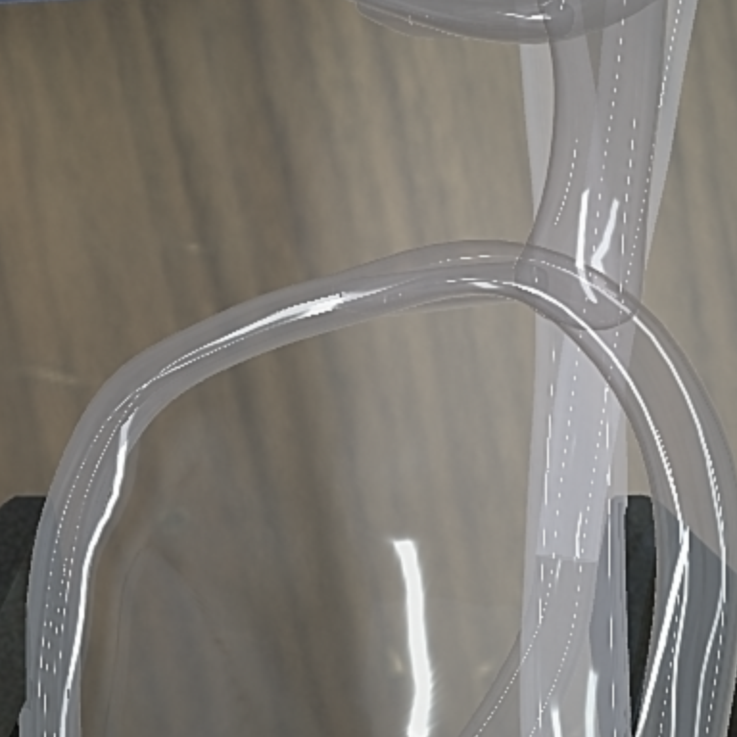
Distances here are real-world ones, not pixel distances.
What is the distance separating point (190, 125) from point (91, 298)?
2.9 centimetres

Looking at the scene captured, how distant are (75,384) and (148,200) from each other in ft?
0.10

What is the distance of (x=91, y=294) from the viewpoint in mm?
208

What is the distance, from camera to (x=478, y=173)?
21.1 centimetres

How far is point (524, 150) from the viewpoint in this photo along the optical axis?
21.1 centimetres

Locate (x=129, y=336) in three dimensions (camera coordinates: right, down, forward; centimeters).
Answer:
(-3.5, -0.5, 20.8)

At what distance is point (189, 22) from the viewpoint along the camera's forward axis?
208mm

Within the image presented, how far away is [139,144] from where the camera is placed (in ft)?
0.68

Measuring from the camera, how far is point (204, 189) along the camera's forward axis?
20.9cm

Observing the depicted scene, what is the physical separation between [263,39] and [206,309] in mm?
41

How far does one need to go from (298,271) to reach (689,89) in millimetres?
63

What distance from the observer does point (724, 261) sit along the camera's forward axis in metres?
0.21

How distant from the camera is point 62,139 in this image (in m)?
0.21

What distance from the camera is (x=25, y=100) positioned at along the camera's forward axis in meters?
0.21

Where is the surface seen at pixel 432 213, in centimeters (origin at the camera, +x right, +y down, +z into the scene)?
(0.9, -2.3, 21.0)

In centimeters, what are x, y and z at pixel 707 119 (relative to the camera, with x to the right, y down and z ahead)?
(5.0, -3.7, 21.2)
